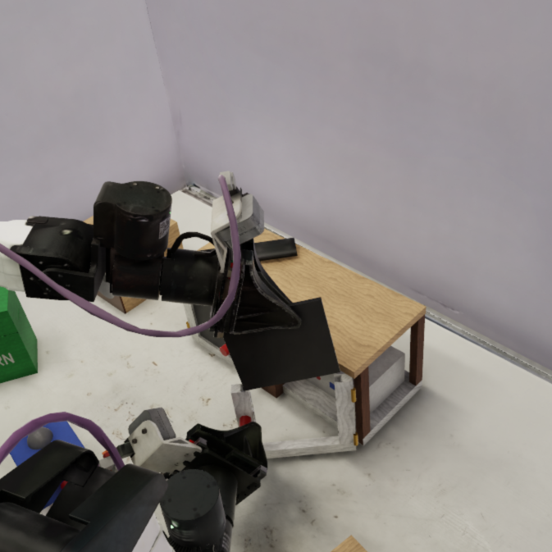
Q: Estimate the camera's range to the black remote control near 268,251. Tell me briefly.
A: Maybe 989 millimetres.
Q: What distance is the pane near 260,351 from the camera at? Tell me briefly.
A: It's roughly 781 millimetres from the lens.
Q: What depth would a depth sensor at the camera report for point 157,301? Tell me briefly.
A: That's 1200 millimetres.
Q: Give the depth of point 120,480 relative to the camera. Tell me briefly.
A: Roughly 457 millimetres from the viewpoint.
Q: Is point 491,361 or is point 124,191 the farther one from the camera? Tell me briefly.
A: I think point 491,361.
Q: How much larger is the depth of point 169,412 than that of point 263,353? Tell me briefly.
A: Point 169,412 sits 211 millimetres further back.
